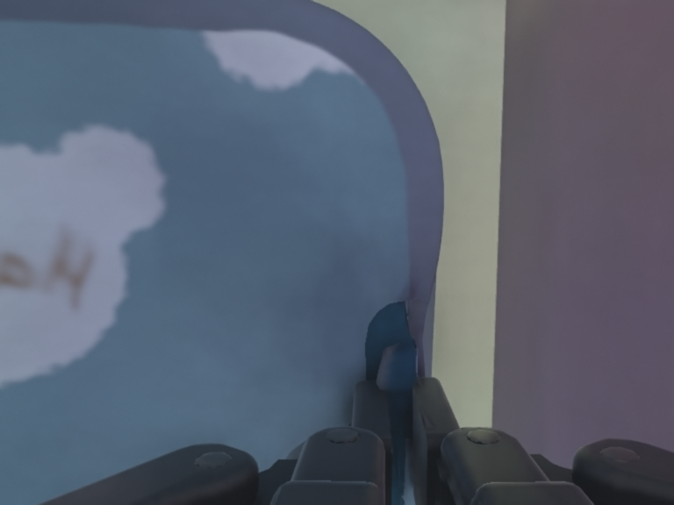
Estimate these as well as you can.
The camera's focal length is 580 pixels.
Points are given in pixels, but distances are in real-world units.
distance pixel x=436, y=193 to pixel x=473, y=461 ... 7 centimetres
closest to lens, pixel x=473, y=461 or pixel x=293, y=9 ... pixel x=473, y=461
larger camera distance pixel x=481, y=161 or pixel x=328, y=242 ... pixel x=481, y=161
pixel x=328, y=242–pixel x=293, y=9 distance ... 5 centimetres
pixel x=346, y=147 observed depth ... 13 centimetres
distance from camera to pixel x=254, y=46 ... 12 centimetres
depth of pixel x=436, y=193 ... 13 centimetres
